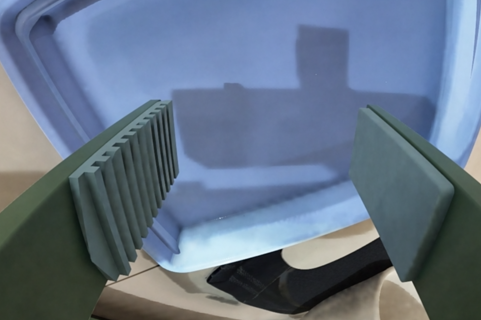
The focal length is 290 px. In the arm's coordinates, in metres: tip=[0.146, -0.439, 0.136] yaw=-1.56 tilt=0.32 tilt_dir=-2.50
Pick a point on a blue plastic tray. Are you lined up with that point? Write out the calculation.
Blue plastic tray: pixel (31, 12)
Where the gripper would land: (235, 53)
Error right in the picture ≈ -0.094 m
Error up in the picture ≈ 0.042 m
Picture right, in the arm's axes = (cos(yaw), sin(yaw)) = (cos(-1.56), sin(-1.56)) = (0.011, -1.000)
Picture up, in the arm's axes = (-sin(yaw), cos(yaw)) = (1.000, 0.011)
Move = error right × picture right + error up × picture up = -0.094 × (0.011, -1.000) + 0.042 × (1.000, 0.011) = (0.041, 0.094) m
New position = tip + move = (0.146, -0.439) + (0.041, 0.094) = (0.187, -0.345) m
Distance to move = √(0.041² + 0.094²) = 0.103 m
Lined up (within 0.02 m)? 0.103 ≥ 0.02, so no
